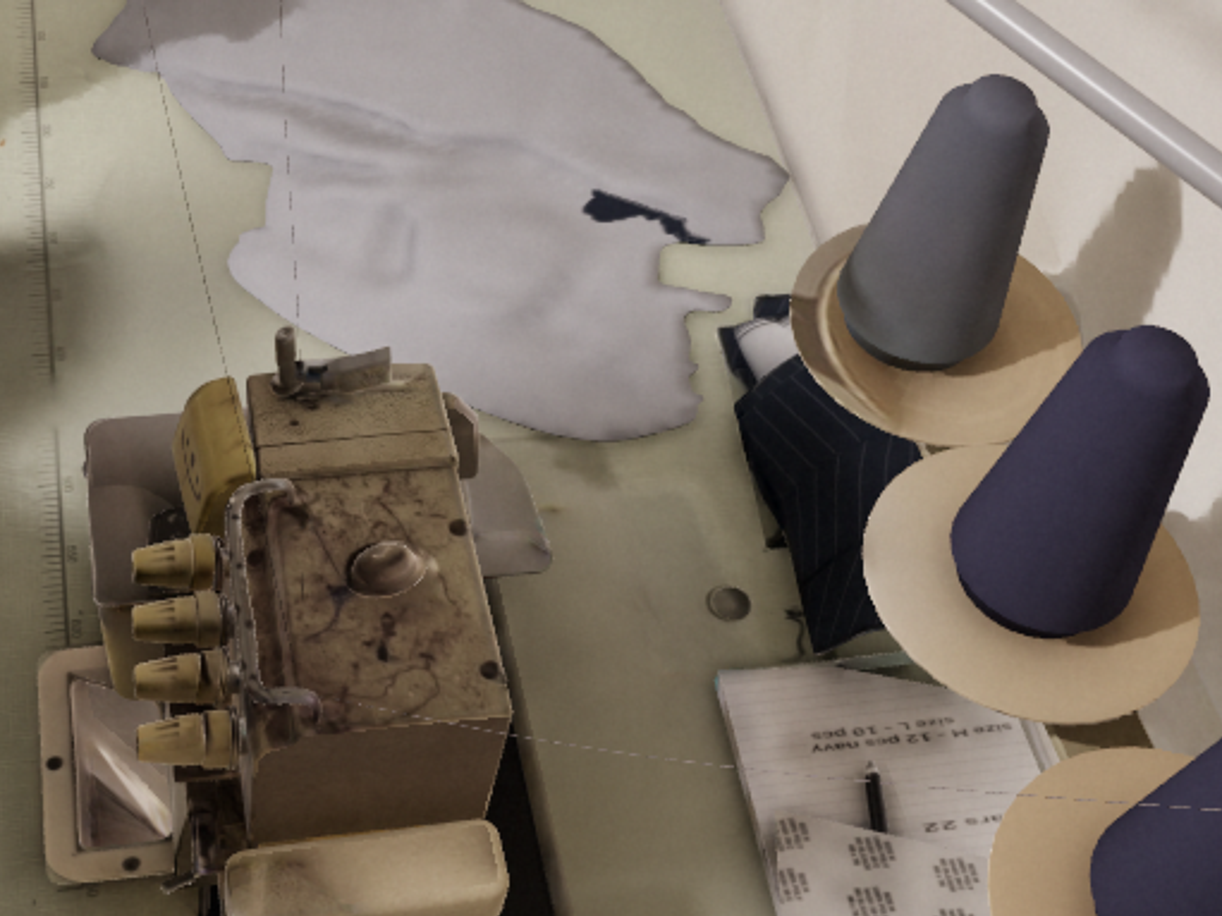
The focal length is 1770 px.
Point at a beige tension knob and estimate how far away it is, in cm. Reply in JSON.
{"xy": [161, 737], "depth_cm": 70.8}
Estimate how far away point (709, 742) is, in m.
0.943
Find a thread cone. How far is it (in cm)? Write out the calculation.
Pixel: (1110, 501)
Opposite edges: (1022, 428), (1157, 533)
Size in pixels = √((1157 − 1022)² + (533 − 428)²) = 171 px
True size ≈ 6.1 cm
Distance from the camera = focal length × true size / size in pixels = 1770 × 6.1 / 171 = 63.1 cm
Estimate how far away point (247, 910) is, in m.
0.717
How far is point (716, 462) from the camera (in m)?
1.059
